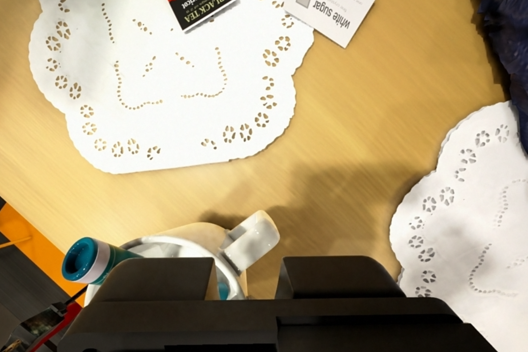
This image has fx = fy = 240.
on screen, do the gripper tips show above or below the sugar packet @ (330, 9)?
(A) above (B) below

B

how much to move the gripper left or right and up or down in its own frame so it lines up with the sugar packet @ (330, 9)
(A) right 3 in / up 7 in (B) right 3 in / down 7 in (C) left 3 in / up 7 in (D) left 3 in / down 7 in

A

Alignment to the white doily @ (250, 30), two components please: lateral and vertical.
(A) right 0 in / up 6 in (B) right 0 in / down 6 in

A

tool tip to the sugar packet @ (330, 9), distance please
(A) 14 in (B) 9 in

B

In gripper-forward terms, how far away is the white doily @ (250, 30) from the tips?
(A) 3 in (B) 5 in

B

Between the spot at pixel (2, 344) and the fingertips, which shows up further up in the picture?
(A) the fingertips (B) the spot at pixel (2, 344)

A

